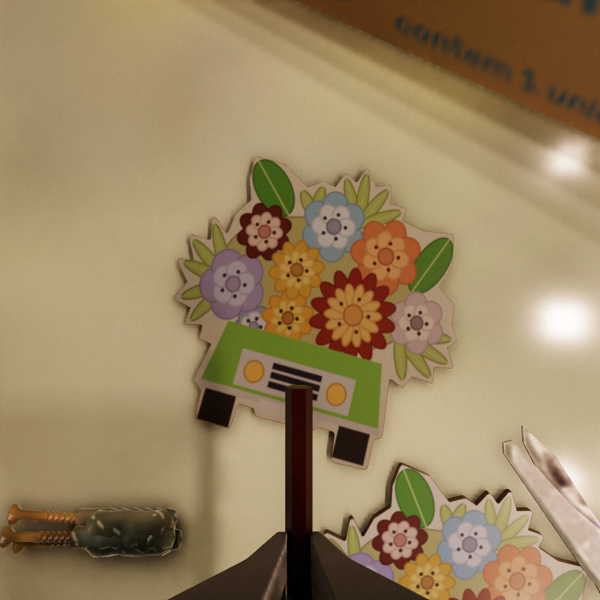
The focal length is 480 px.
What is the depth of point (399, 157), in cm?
19.2
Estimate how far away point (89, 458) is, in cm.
19.2
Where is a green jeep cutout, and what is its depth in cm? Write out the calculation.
Location: (350, 310)
Endpoints: (177, 261), (449, 346)
Span in the image = √((449 − 177)² + (346 − 261)²) = 285 px
Actual span ≈ 11.1 cm
Depth = focal length × actual span / span in the image = 480 × 11.1 / 285 = 18.7 cm
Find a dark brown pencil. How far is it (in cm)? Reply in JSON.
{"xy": [300, 551], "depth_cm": 13.0}
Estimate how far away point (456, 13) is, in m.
0.16
